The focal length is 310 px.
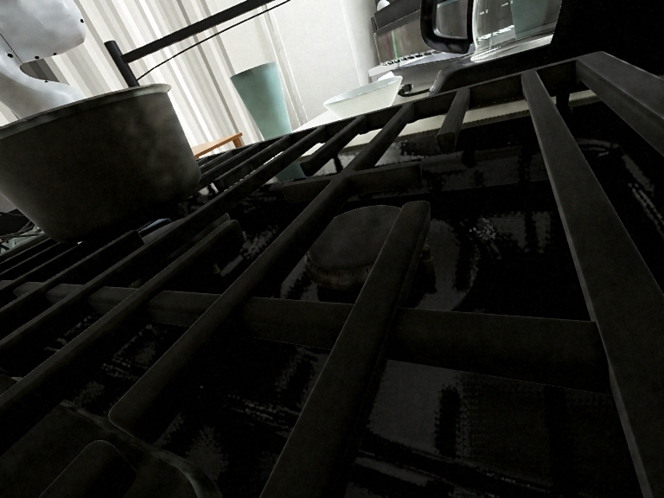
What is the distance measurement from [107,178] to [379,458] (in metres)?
0.23

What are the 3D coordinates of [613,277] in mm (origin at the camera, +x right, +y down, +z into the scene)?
(57, 6, 62)

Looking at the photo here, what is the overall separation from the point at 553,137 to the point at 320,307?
0.12m

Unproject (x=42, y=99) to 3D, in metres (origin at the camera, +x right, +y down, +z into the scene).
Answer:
(-0.501, -0.258, 0.528)

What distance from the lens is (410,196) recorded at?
280mm

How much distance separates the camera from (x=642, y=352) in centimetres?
4.9

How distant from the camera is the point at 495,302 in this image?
15.0 cm

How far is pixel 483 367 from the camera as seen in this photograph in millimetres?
65

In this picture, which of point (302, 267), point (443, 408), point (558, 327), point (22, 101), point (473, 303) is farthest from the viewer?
point (22, 101)

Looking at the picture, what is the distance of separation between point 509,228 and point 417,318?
15.7cm

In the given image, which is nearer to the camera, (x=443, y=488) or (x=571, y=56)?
(x=443, y=488)

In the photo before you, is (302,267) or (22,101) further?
(22,101)

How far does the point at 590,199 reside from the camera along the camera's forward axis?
0.09 m

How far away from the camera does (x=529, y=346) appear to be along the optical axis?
5.9 centimetres

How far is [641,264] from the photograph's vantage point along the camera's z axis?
2.47 inches

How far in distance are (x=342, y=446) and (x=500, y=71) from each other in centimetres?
38.7

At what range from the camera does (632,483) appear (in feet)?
0.28
